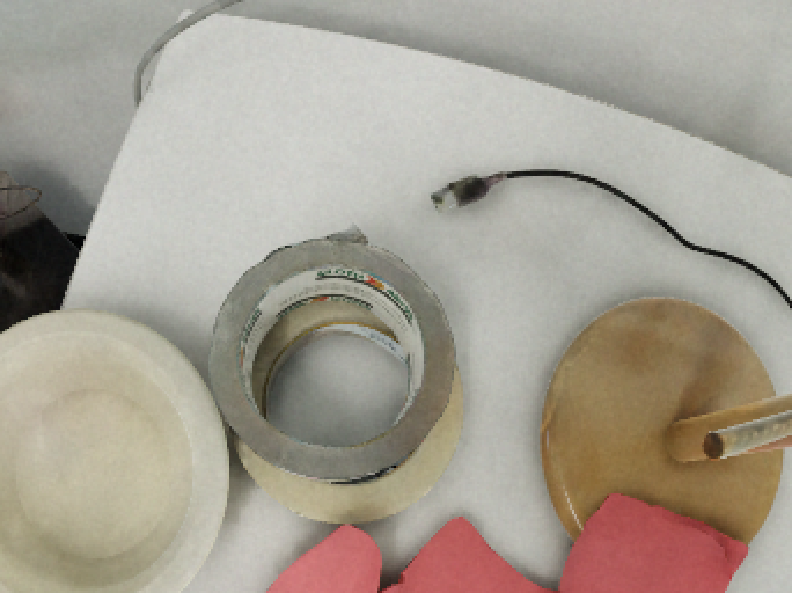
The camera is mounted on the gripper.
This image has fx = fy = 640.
Prompt: How wide is the grey tape roll located at 288,283 where the fingers would close on it in meters? Leave out the unit.
Response: 0.102

Prompt: How far off is the grey tape roll located at 288,283 from whoever took this picture in meters? Leave out the unit.
Response: 0.276

